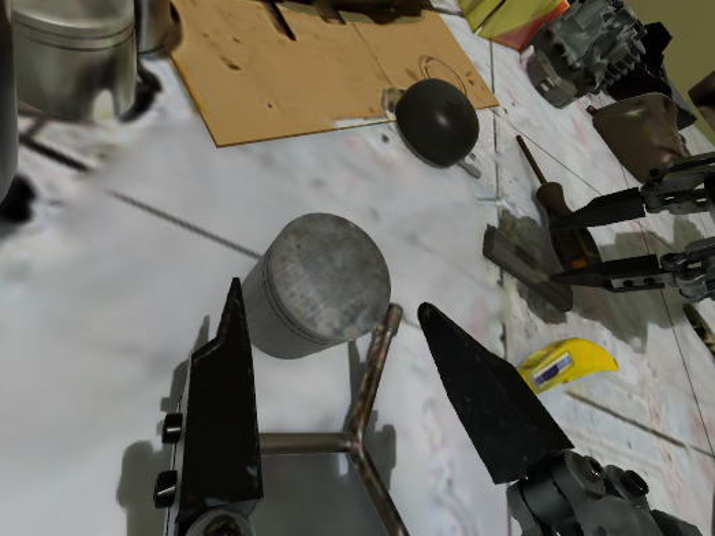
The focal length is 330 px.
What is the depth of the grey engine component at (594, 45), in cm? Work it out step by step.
Actual size: about 10.0 cm
Edges: (561, 13), (614, 64)
Size in pixels = sqrt((614 - 561)^2 + (64 - 13)^2) = 74 px
Depth = focal length * actual size / size in pixels = 330 * 10.0 / 74 = 44.6 cm
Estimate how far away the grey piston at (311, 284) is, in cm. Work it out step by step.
Actual size: about 5.0 cm
Edges: (289, 223), (334, 345)
Size in pixels = sqrt((334 - 289)^2 + (345 - 223)^2) = 130 px
Depth = focal length * actual size / size in pixels = 330 * 5.0 / 130 = 12.7 cm
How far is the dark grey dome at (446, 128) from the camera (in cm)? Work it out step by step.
Actual size: about 7.6 cm
Edges: (406, 88), (470, 152)
Size in pixels = sqrt((470 - 406)^2 + (152 - 88)^2) = 91 px
Depth = focal length * actual size / size in pixels = 330 * 7.6 / 91 = 27.6 cm
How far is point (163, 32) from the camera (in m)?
0.193
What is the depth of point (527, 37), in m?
0.509
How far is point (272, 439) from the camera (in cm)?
13.7
